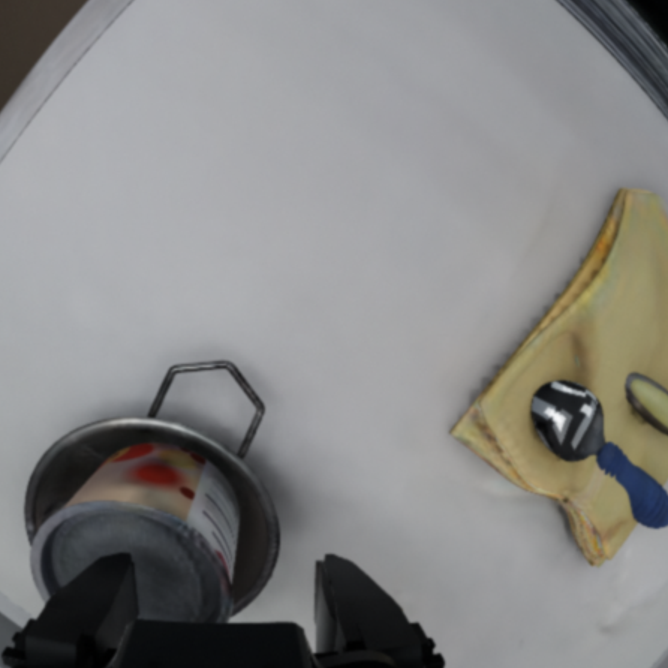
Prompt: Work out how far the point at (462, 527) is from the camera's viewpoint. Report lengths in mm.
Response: 217 mm

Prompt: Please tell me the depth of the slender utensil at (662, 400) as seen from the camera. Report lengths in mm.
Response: 211 mm

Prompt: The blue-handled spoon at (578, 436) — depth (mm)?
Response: 196 mm

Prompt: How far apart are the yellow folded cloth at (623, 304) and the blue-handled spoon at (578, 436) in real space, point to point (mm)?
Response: 63 mm

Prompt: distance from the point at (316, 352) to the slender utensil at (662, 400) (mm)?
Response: 184 mm

